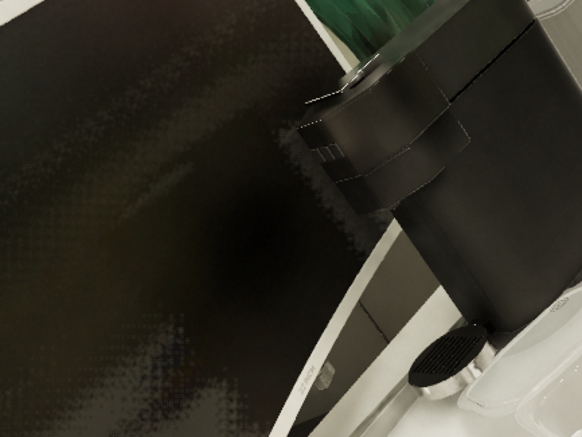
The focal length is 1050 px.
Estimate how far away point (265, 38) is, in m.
1.11
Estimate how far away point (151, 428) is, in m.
0.77
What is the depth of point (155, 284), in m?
0.85
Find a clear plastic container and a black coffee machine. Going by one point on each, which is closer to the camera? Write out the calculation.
Clear plastic container: at (562, 343), depth ≈ 88.2 cm
Black coffee machine: at (477, 203), depth ≈ 97.7 cm
Compare the depths: 88.2 < 97.7
Closer to the camera: clear plastic container
